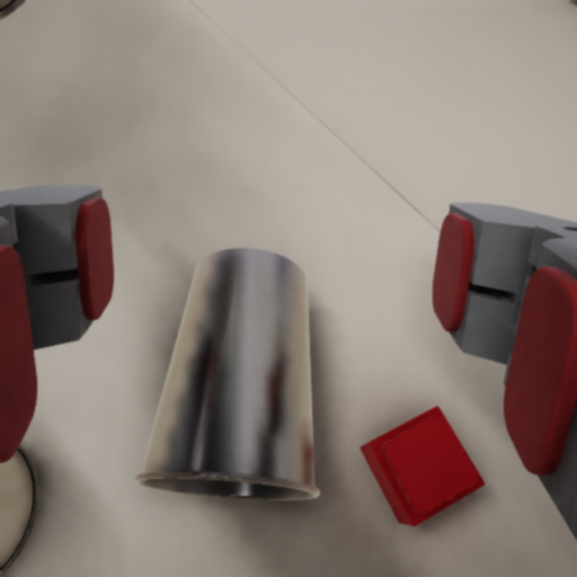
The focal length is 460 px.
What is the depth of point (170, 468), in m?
0.134
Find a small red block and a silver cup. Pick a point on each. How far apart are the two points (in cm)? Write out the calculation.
Small red block: at (440, 465), depth ≈ 16.7 cm
Silver cup: at (233, 373), depth ≈ 14.6 cm
Offset in the image plane ≈ 8.1 cm
Depth offset = 16.7 - 14.6 = 2.1 cm
Distance = √(offset in the image plane² + depth offset²) = √(8.1² + 2.1²) = 8.4 cm
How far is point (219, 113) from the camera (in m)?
0.260
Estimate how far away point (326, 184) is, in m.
0.244
